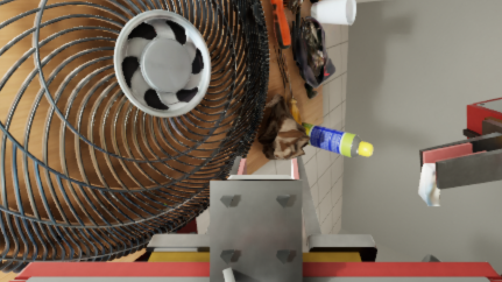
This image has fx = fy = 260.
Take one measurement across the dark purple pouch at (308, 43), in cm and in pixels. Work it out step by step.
Physical size ≈ 24.0 cm
Opposite edges: (298, 7), (320, 84)
Size in the image = √((320 - 298)² + (84 - 7)²) = 80 px
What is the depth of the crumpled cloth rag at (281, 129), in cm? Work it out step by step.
Physical size ≈ 10.1 cm
Opposite edges: (261, 144), (295, 120)
Size in the image = √((295 - 261)² + (144 - 120)²) = 42 px
Depth = focal length × physical size / size in the image = 260 × 10.1 / 42 = 62.5 cm
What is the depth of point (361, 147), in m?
0.698
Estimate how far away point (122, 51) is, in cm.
26.6
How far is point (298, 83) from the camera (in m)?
0.769
